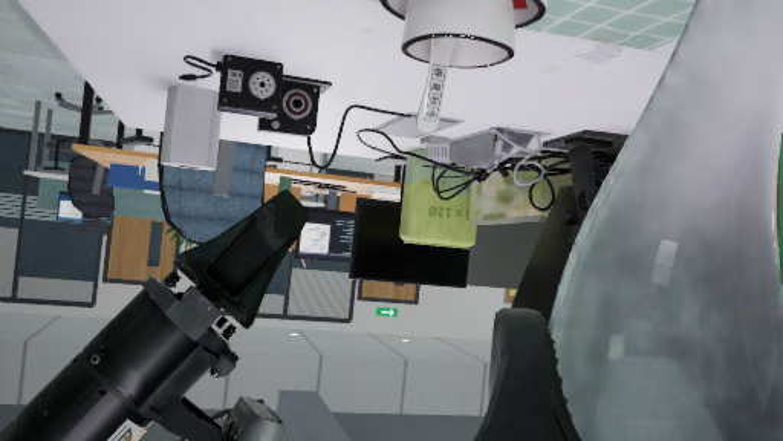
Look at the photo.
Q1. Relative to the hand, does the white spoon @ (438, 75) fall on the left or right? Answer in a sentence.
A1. Aligning the TCP with the white spoon @ (438, 75) requires a shift to the left.

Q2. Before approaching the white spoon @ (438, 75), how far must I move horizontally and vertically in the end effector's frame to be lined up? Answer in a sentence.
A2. The alignment correction needed for the white spoon @ (438, 75) in the end effector's frame is 1.7 centimetres left and 4.8 centimetres down.

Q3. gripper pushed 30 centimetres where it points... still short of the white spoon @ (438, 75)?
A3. yes

